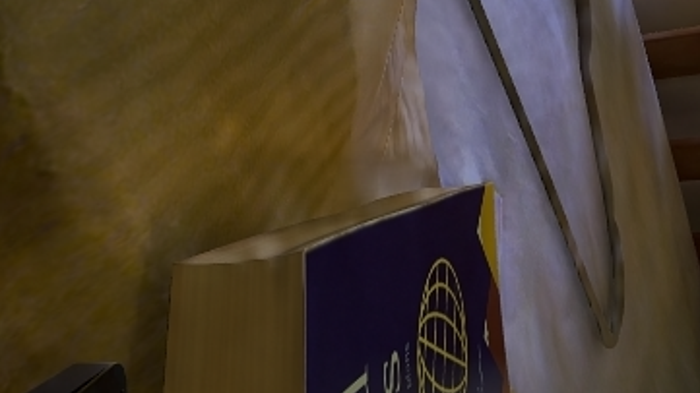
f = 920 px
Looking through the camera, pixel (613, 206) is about 22.3 inches away.
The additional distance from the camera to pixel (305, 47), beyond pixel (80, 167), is 1.9 inches.
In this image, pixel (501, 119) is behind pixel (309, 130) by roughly 8.2 inches.
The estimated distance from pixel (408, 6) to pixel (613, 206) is 11.3 inches.
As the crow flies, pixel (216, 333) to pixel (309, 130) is 3.1 inches.
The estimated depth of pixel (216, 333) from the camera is 6.9 inches.
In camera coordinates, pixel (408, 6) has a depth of 13.0 inches.
